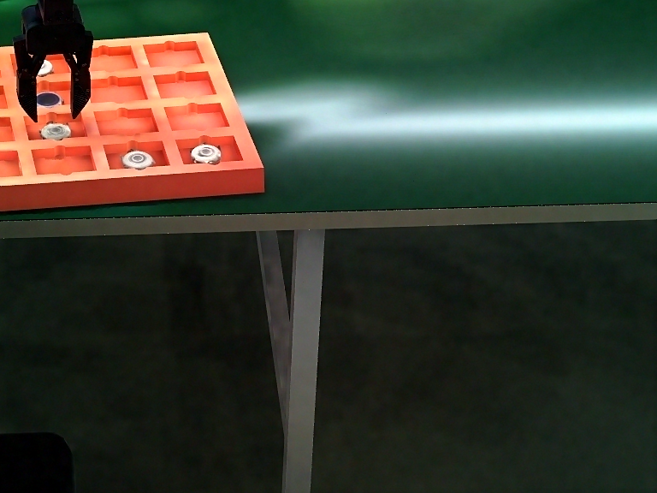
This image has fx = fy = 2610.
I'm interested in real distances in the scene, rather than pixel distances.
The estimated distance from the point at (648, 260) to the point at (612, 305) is 0.15 m.
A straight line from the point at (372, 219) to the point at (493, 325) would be 1.03 m long.
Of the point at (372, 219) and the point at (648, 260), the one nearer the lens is the point at (372, 219).
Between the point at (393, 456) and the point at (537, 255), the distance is 0.62 m.
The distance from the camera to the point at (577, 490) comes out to 4.28 m.
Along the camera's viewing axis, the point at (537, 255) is 4.77 m out.
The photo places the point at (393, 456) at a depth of 4.32 m.
